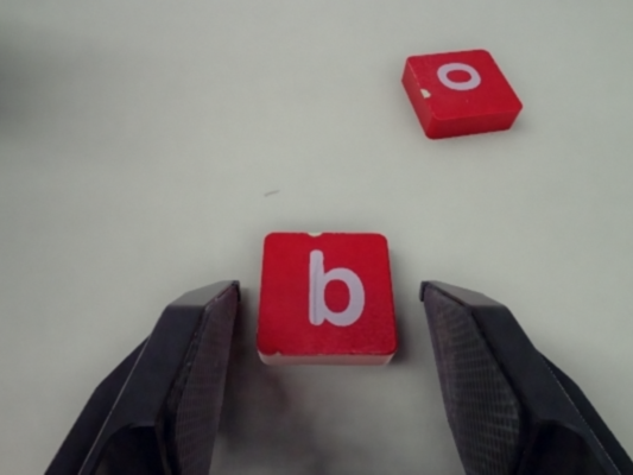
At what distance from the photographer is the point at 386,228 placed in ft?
0.397

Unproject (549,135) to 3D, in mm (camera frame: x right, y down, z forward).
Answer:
(80, -35, 142)

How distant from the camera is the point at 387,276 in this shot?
0.103 metres

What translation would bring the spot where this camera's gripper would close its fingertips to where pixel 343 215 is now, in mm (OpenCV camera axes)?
(4, -20, 16)

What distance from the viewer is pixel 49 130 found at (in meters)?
0.137

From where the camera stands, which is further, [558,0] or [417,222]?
[558,0]

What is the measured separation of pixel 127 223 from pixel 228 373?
0.053 meters

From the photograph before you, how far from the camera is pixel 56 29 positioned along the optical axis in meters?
0.163

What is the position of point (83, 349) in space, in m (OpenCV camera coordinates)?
(-0.056, 0.027, 0.102)

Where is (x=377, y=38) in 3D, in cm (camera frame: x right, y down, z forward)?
(2.4, -7.9, 16.7)

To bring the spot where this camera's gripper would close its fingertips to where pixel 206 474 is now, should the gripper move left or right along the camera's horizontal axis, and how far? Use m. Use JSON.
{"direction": "left", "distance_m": 0.023}

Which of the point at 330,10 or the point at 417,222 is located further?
the point at 330,10

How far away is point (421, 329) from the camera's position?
0.348 ft

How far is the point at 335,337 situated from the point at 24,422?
7.0 cm

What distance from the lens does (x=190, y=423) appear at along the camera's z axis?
0.207 ft

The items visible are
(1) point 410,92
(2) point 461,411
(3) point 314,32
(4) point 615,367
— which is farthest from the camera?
(3) point 314,32

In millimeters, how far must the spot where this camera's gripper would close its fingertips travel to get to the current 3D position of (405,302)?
20

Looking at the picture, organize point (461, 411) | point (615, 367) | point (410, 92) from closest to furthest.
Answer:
point (461, 411) → point (615, 367) → point (410, 92)

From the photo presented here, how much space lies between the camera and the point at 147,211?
0.122 m

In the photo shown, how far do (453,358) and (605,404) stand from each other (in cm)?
4.7

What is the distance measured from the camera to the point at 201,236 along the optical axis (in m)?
0.118

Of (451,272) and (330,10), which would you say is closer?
(451,272)

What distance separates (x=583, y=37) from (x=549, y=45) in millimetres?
18

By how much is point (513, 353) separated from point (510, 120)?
0.099m

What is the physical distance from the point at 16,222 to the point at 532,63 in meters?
0.185

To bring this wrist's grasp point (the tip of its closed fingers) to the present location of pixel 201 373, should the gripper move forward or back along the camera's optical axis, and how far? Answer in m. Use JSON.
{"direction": "back", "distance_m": 0.037}

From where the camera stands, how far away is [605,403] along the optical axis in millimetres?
98
